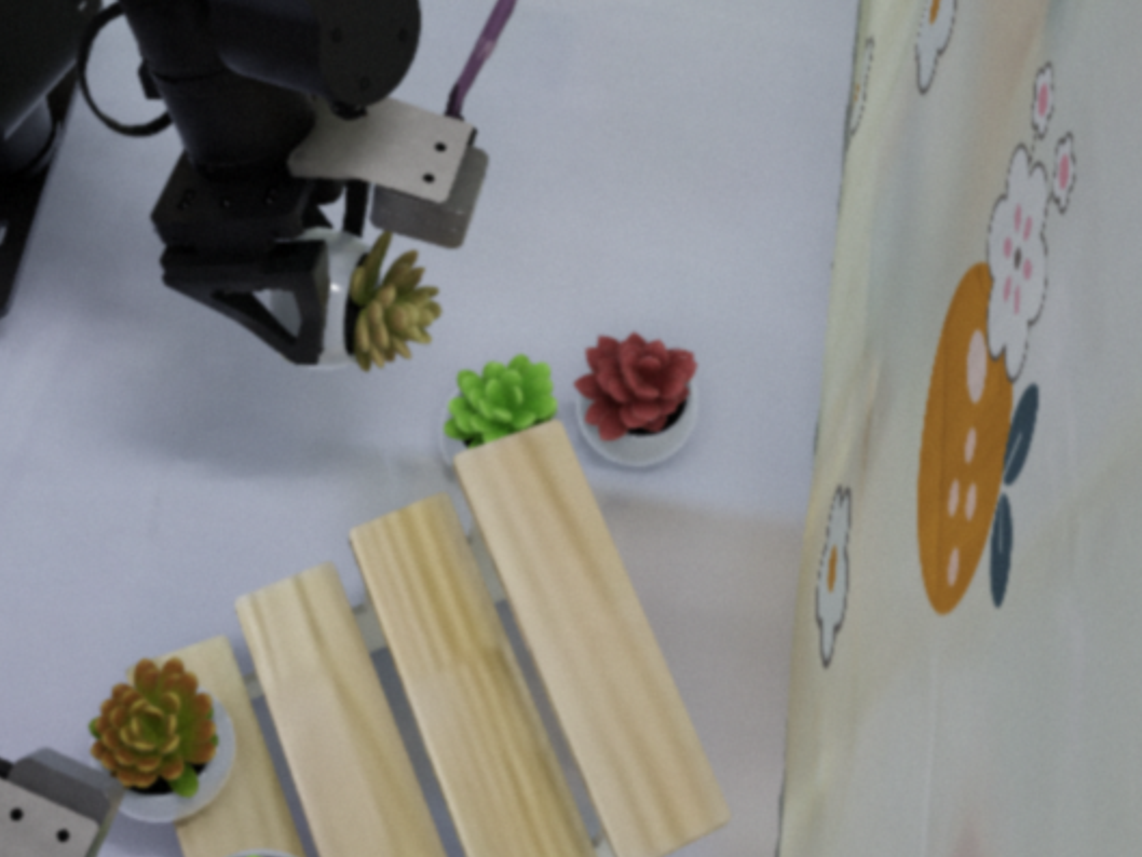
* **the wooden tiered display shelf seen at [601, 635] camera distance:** 0.94 meters
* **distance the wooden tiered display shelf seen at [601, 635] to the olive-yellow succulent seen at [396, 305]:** 0.17 meters
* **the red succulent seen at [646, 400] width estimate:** 0.06 meters
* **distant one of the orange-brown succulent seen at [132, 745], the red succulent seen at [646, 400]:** the red succulent
